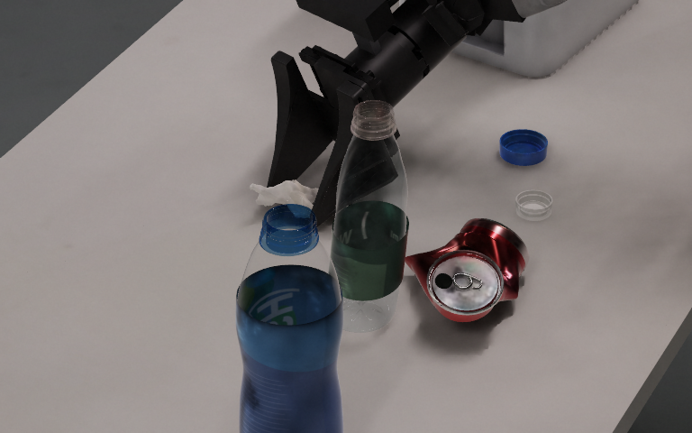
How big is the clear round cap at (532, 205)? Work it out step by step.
True span ~ 3.0 cm
Edges: (515, 205), (552, 205)
Span in pixels = 552 - 515 = 37 px
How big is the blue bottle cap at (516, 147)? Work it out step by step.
True span ~ 4.1 cm
Edges: (499, 147), (547, 147)
Span in pixels = 547 - 499 = 48 px
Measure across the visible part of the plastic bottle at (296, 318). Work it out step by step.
True span ~ 7.2 cm
Edges: (235, 318), (343, 318)
Span in pixels = 343 - 235 = 108 px
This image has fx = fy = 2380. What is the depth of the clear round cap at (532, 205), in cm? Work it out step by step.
Distance = focal length * true span / span in pixels = 2380 * 3.0 / 37 = 193.0 cm
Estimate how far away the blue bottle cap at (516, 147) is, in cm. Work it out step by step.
Distance = focal length * true span / span in pixels = 2380 * 4.1 / 48 = 203.3 cm
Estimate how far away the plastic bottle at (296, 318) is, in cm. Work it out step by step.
Distance = focal length * true span / span in pixels = 2380 * 7.2 / 108 = 158.7 cm
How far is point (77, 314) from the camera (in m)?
1.833
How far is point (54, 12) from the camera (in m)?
3.849
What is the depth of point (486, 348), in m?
1.794
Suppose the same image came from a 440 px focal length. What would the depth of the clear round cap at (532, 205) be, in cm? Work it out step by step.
Distance = focal length * true span / span in pixels = 440 * 3.0 / 37 = 35.7 cm
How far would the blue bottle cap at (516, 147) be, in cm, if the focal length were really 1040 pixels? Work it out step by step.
Distance = focal length * true span / span in pixels = 1040 * 4.1 / 48 = 88.8 cm
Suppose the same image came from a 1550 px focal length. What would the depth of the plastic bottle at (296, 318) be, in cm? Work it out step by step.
Distance = focal length * true span / span in pixels = 1550 * 7.2 / 108 = 103.3 cm
